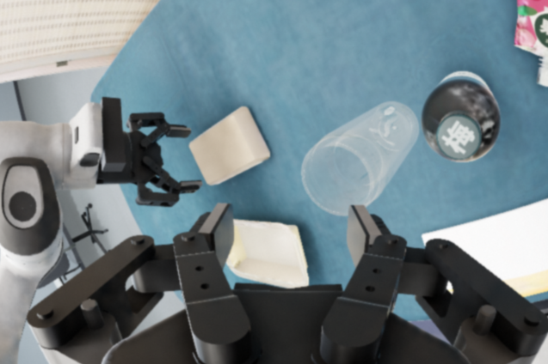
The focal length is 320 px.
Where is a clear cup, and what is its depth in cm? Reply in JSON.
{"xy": [349, 161], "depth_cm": 32.3}
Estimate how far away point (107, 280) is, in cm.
7.7
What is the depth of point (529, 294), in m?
0.33
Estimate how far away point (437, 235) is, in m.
0.39
